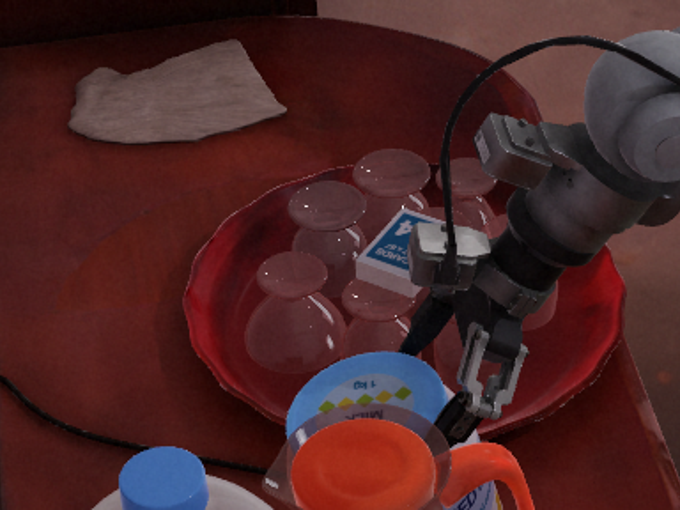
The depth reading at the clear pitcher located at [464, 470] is 1.51 m.
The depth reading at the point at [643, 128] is 1.57 m.
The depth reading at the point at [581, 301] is 2.09 m.
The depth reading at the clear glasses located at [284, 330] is 2.03 m.
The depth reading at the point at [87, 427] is 2.01 m.
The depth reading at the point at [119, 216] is 2.22 m.
